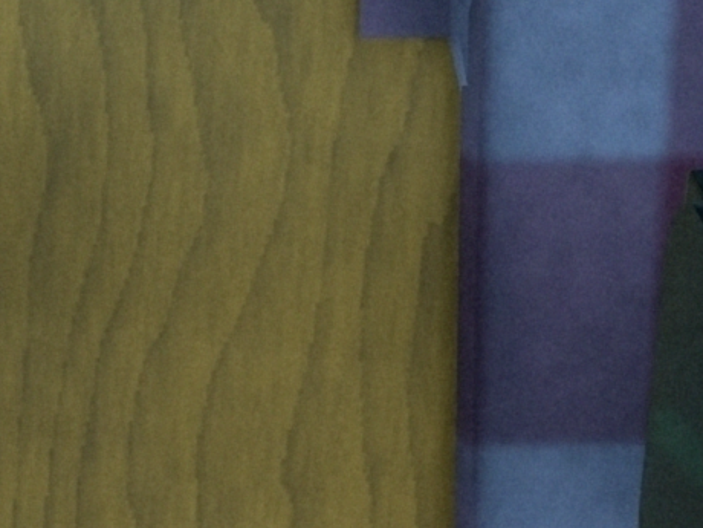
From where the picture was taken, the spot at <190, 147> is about 6.8 inches away.
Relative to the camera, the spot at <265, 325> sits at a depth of 7.0 inches.
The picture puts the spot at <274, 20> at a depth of 6.6 inches.
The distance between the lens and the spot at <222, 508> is 7.3 inches.
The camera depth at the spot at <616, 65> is 6.5 inches.
